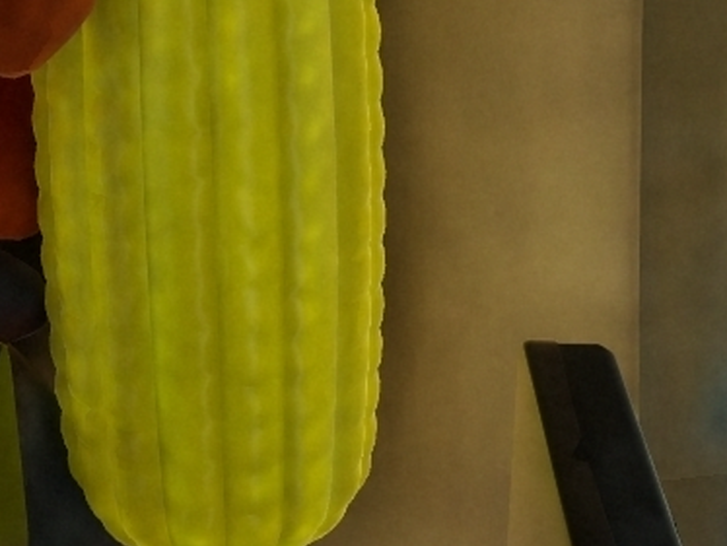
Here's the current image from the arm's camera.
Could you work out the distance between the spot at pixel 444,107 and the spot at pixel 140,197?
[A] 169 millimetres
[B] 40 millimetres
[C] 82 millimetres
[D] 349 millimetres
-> [B] 40 millimetres
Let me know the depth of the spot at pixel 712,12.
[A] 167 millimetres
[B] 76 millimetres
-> [A] 167 millimetres
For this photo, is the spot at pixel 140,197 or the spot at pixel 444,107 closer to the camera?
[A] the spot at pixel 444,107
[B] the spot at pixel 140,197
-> [B] the spot at pixel 140,197
